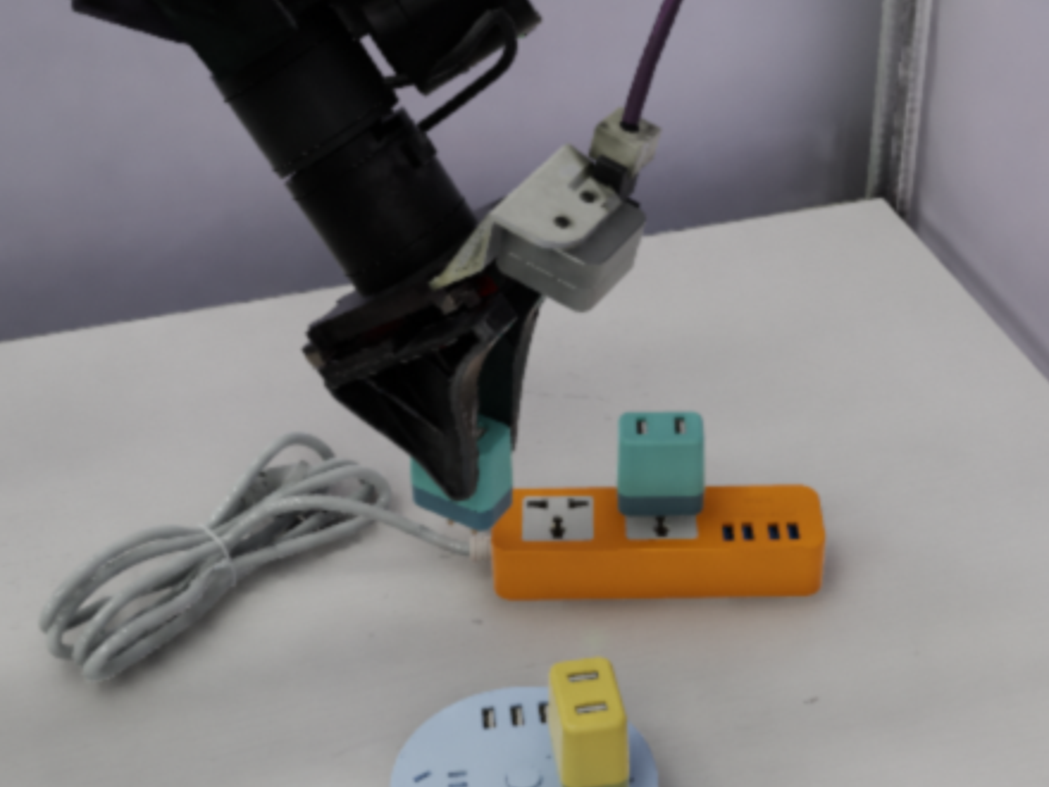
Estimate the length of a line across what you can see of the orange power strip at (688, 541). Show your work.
True size ≈ 17.1 cm
Edges: (470, 544), (824, 540)
Size in the image = √((824 - 470)² + (544 - 540)²) = 354 px
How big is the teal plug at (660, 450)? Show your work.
True size ≈ 5.0 cm
Edges: (660, 412), (660, 515)
Size in the image = 515 - 412 = 103 px
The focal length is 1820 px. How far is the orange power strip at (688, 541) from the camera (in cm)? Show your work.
Distance = focal length · true size / size in the image = 1820 · 17.1 / 354 = 87.9 cm
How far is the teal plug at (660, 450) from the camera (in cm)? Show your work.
Distance = focal length · true size / size in the image = 1820 · 5.0 / 103 = 88.3 cm
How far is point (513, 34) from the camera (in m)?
0.690
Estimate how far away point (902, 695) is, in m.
0.825
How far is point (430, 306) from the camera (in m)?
0.722
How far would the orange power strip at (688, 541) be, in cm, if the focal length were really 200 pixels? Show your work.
Distance = focal length · true size / size in the image = 200 · 17.1 / 354 = 9.7 cm
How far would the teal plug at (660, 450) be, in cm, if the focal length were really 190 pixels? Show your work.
Distance = focal length · true size / size in the image = 190 · 5.0 / 103 = 9.2 cm
